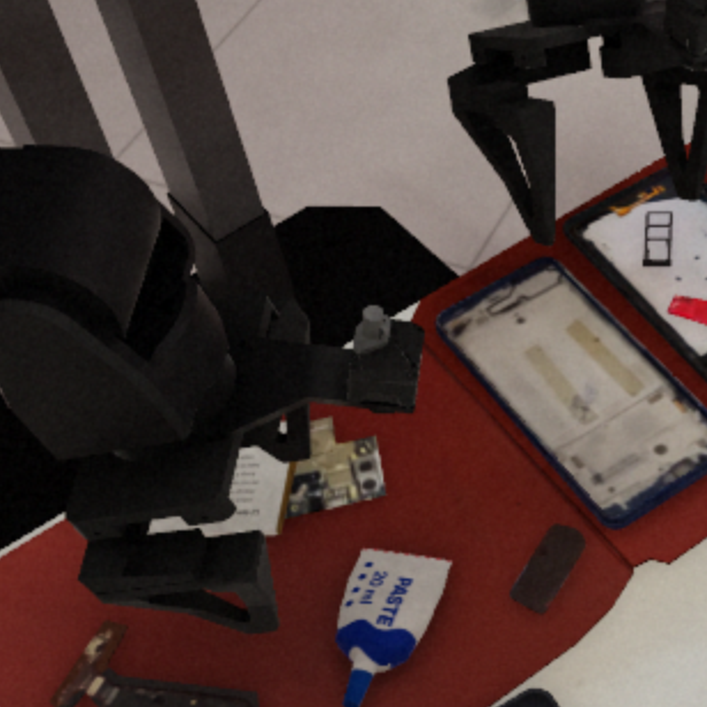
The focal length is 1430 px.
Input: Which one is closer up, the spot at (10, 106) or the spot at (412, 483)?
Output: In the comparison between the spot at (10, 106) and the spot at (412, 483), the closer to the camera is the spot at (412, 483).
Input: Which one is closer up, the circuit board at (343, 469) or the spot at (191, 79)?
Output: In the comparison between the circuit board at (343, 469) and the spot at (191, 79), the closer to the camera is the circuit board at (343, 469).
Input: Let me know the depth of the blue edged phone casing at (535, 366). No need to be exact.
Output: The camera's distance to the blue edged phone casing at (535, 366) comes out to 72 centimeters.
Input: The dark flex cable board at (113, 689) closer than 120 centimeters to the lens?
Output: Yes
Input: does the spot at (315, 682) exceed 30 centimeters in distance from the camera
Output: Yes
